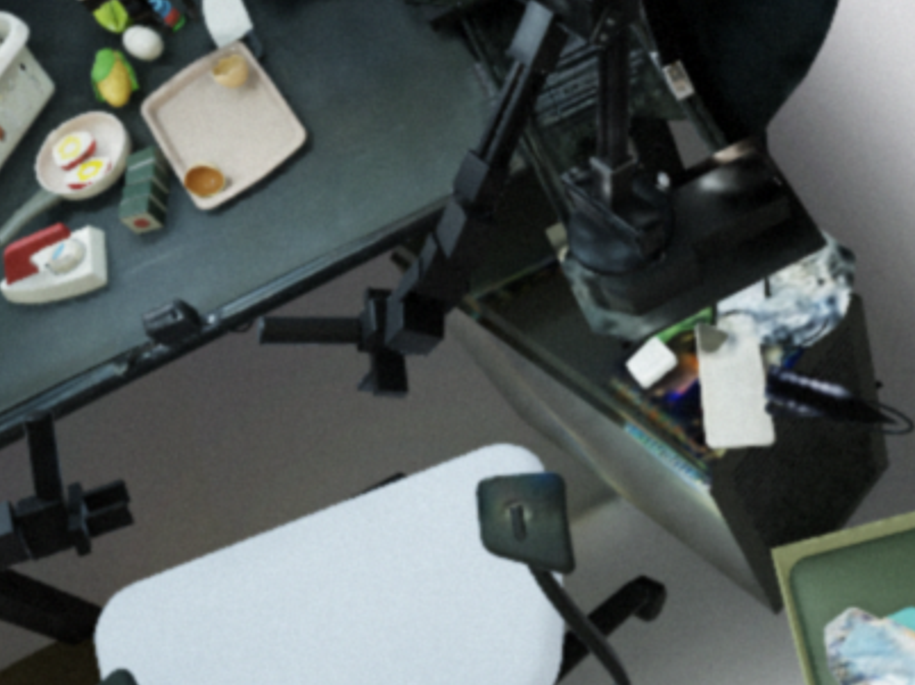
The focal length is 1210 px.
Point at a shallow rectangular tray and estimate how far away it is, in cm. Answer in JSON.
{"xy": [215, 114], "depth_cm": 145.7}
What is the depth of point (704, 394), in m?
1.29
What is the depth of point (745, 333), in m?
1.32
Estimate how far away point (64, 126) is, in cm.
147.0
